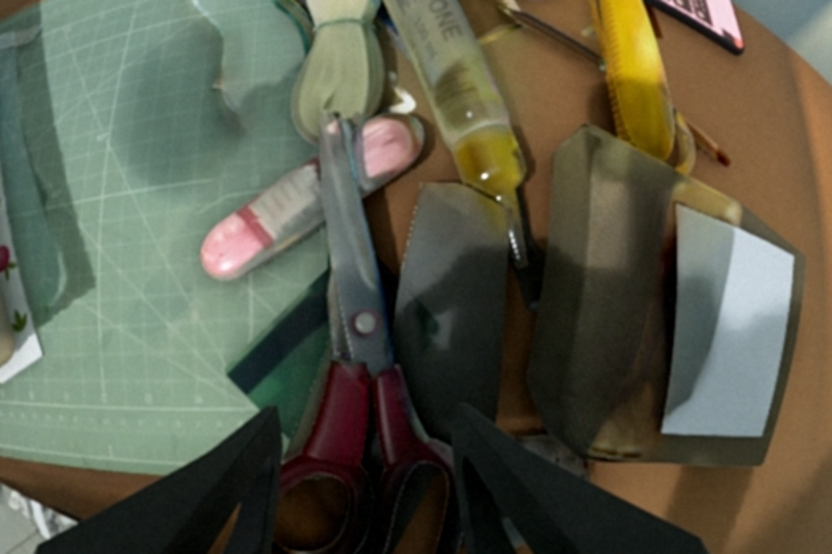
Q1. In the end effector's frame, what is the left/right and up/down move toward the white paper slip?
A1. right by 16.1 centimetres / up by 1.3 centimetres

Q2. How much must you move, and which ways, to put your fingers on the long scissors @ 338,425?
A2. left by 1.1 centimetres / down by 3.6 centimetres / forward by 3.9 centimetres

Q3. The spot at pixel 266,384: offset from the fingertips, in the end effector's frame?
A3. left by 4.1 centimetres / down by 2.5 centimetres / forward by 5.2 centimetres

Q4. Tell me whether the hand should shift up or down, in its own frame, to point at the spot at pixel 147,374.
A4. down

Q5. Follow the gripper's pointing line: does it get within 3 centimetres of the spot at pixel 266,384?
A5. no

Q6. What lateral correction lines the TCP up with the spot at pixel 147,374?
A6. left by 9.9 centimetres

